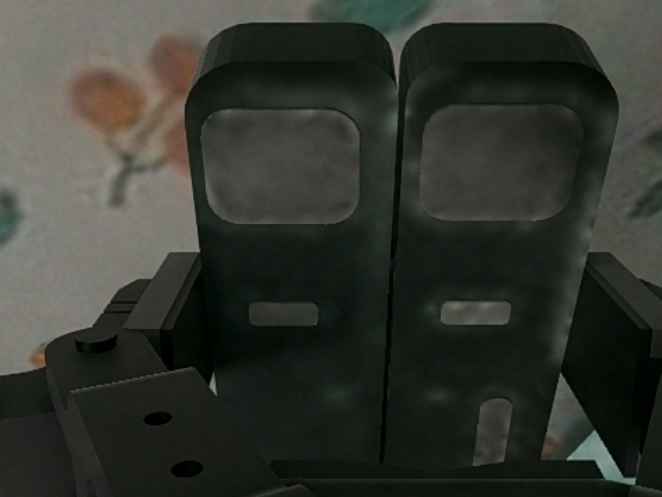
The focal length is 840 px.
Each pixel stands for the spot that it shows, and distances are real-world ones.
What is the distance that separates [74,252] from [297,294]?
0.132 m

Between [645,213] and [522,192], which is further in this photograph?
[645,213]

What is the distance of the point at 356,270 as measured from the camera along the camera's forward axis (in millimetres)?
133

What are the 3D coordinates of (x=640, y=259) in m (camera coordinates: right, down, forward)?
(0.095, 0.003, 0.256)

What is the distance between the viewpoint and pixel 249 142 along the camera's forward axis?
11.8cm

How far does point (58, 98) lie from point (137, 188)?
3.3cm

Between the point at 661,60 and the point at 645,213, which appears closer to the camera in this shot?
the point at 661,60

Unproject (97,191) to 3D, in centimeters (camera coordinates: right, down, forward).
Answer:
(-6.6, -1.6, 23.5)

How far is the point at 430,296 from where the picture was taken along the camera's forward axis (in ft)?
0.448

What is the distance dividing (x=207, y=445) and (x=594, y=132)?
75mm

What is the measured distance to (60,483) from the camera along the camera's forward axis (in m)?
0.099

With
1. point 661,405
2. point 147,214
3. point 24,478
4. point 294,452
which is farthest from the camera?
point 147,214

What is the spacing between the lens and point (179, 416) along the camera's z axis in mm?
74

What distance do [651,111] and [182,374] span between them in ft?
0.594

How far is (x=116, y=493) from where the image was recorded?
0.207 feet

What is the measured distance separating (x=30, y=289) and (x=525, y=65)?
19.0 centimetres

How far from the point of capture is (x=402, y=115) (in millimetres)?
121

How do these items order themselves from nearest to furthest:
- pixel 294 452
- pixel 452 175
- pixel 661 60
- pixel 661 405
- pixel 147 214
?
pixel 661 405, pixel 452 175, pixel 294 452, pixel 661 60, pixel 147 214

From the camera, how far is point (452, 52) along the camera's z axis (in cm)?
11.4

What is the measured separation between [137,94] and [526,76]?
0.429 ft

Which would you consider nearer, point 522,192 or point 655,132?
point 522,192

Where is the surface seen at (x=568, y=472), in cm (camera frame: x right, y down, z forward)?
(2.2, 2.1, 7.8)

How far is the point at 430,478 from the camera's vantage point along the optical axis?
78 mm
